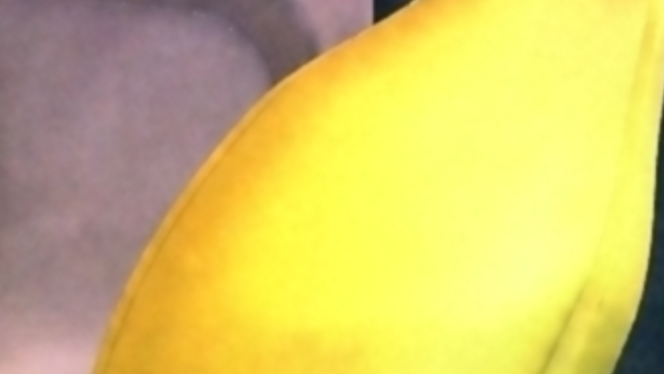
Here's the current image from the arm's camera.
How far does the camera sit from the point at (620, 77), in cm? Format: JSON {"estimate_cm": 13.2}
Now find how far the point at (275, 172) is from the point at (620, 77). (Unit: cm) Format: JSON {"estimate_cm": 2.6}
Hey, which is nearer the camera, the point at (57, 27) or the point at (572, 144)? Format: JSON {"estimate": "point at (572, 144)"}
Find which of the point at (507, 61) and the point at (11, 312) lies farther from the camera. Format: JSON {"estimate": "point at (11, 312)"}
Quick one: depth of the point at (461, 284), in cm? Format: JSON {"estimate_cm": 12.2}
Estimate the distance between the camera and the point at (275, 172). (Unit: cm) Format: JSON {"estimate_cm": 12.8}
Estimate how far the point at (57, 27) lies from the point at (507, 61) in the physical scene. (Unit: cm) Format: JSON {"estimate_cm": 12.5}
